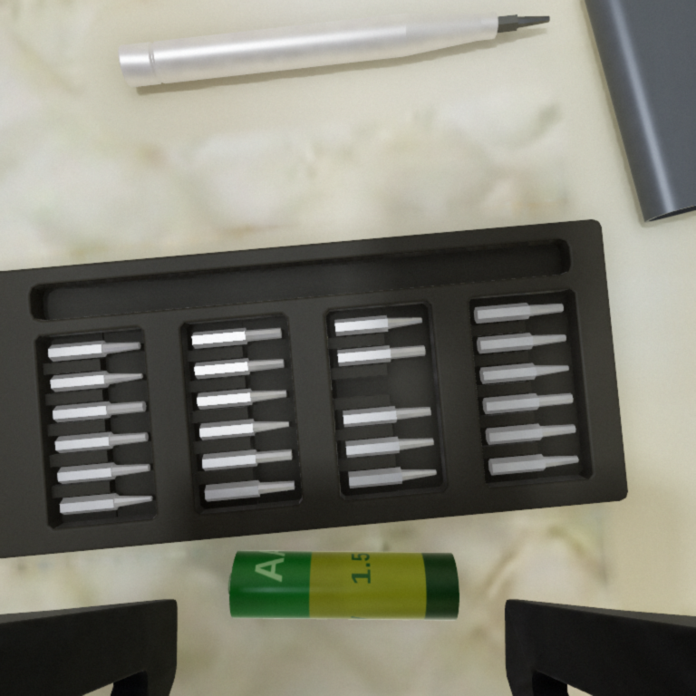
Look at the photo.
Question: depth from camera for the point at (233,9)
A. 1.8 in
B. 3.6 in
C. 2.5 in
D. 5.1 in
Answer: D

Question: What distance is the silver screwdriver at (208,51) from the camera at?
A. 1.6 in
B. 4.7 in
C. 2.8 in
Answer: B

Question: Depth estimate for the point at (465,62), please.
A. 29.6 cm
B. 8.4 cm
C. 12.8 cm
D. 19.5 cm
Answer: C

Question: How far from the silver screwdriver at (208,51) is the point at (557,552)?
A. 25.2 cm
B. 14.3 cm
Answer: B

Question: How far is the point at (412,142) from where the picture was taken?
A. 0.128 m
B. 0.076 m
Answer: A

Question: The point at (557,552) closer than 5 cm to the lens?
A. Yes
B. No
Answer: B

